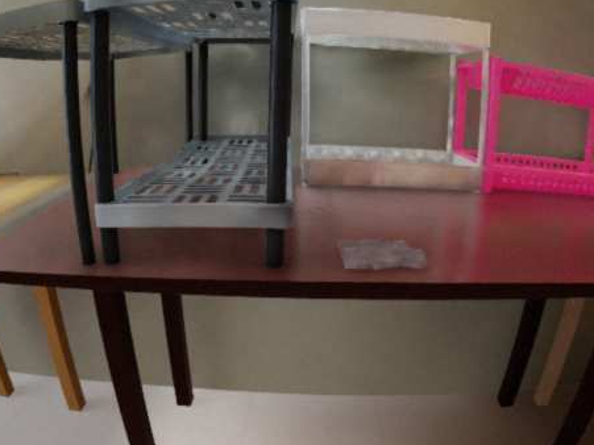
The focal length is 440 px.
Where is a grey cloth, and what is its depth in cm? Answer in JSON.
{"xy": [354, 250], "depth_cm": 50.1}
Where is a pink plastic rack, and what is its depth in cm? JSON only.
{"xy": [491, 116], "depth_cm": 77.2}
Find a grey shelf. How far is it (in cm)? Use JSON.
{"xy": [70, 45], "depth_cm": 38.4}
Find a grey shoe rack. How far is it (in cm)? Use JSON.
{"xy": [148, 215], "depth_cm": 44.6}
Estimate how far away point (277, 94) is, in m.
0.405
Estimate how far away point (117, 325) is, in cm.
77.3
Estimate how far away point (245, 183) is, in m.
0.594
